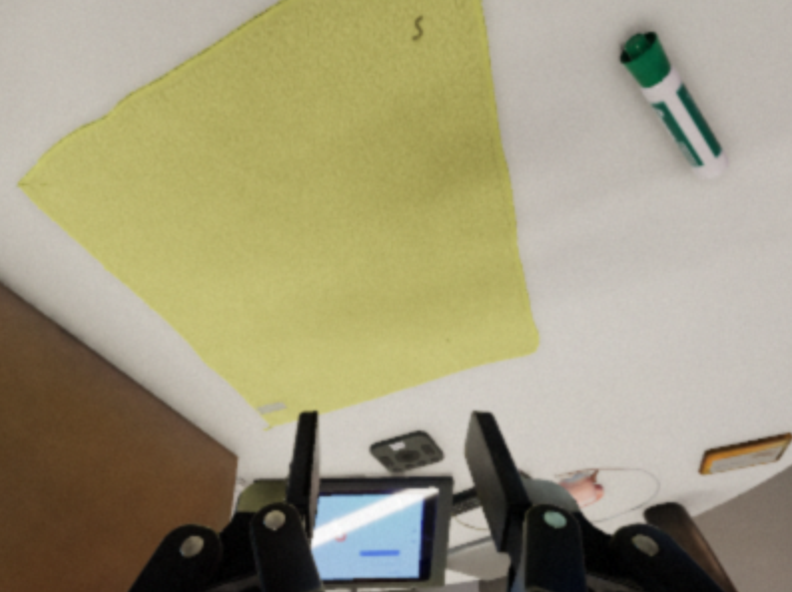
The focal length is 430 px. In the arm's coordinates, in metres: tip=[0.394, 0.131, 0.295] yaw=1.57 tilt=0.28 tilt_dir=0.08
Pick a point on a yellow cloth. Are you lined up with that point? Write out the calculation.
Yellow cloth: pixel (350, 156)
Spot straight below the gripper: (362, 161)
Gap right in the picture ≈ -0.008 m
Gap up in the picture ≈ 0.004 m
Picture right, in the arm's axes = (cos(yaw), sin(yaw)) = (cos(1.57), sin(1.57)) = (0.001, 1.000)
Picture up, in the arm's axes = (-sin(yaw), cos(yaw)) = (-1.000, 0.001)
Move = gap right × picture right + gap up × picture up = -0.008 × (0.001, 1.000) + 0.004 × (-1.000, 0.001) = (-0.004, -0.008) m
New position = tip + move = (0.394, 0.131) + (-0.004, -0.008) = (0.390, 0.123) m
Distance to move = √((-0.004)² + (-0.008)²) = 0.009 m
Lined up (within 0.02 m)? 0.009 < 0.02, so yes
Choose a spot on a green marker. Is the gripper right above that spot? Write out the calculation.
Green marker: pixel (673, 110)
Spot straight below the gripper: (362, 161)
Gap right in the picture ≈ 0.187 m
Gap up in the picture ≈ 0.036 m
Picture right, in the arm's axes = (cos(yaw), sin(yaw)) = (cos(1.57), sin(1.57)) = (0.001, 1.000)
Picture up, in the arm's axes = (-sin(yaw), cos(yaw)) = (-1.000, 0.001)
Move = gap right × picture right + gap up × picture up = 0.187 × (0.001, 1.000) + 0.036 × (-1.000, 0.001) = (-0.036, 0.187) m
New position = tip + move = (0.394, 0.131) + (-0.036, 0.187) = (0.358, 0.318) m
Distance to move = √((-0.036)² + 0.187²) = 0.190 m
Lined up (within 0.02 m)? 0.190 ≥ 0.02, so no
